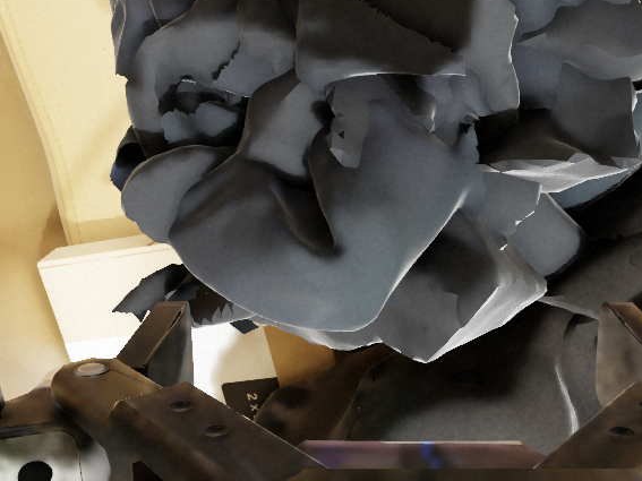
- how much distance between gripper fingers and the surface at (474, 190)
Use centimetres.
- roughly 12.4 cm
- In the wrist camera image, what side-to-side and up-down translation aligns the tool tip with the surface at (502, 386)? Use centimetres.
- 5.0 cm to the right and 7.5 cm down.
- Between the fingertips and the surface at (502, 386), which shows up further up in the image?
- In the image, the fingertips appear further up.
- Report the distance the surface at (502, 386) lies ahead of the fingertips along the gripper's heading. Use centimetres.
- 13.5 cm along the approach axis.
